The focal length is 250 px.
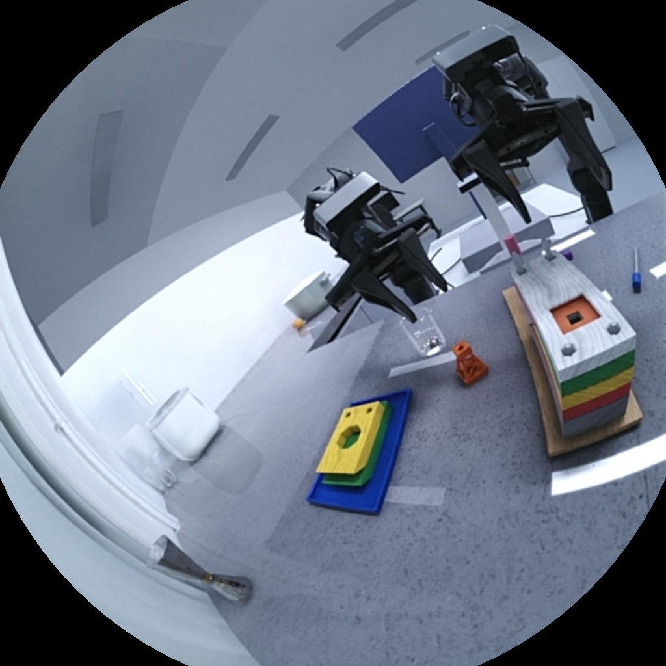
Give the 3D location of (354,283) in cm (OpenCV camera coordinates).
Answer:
(2.2, -5.2, 26.2)

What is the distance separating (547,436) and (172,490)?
0.896 metres

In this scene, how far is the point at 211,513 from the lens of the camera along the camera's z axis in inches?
13.66

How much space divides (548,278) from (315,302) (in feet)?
3.237

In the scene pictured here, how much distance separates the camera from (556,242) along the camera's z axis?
0.290 m

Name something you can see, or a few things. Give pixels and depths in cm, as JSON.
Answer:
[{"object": "white slab", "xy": [542, 283], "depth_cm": 15.0}, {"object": "white container", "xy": [149, 457], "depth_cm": 59.1}, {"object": "red slab", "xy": [597, 400], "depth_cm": 9.0}, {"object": "yellow slab", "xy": [361, 415], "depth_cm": 28.4}, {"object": "derrick", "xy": [462, 350], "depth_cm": 23.7}, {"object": "tray", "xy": [344, 495], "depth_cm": 22.9}]

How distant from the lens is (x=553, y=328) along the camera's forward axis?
116mm

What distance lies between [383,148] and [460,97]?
80.9cm

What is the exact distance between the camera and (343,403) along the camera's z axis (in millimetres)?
397

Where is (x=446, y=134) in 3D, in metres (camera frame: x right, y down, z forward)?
(0.428, -0.750, 0.665)

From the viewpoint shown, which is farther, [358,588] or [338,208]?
[338,208]

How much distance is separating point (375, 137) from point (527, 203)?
629 mm

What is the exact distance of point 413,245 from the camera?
9.72 inches

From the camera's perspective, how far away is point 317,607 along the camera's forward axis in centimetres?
12.3

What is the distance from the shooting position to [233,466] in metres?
0.456

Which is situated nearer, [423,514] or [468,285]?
[423,514]

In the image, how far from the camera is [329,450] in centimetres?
26.9

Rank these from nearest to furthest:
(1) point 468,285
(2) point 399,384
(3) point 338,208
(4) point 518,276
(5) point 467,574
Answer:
(5) point 467,574 < (4) point 518,276 < (3) point 338,208 < (2) point 399,384 < (1) point 468,285
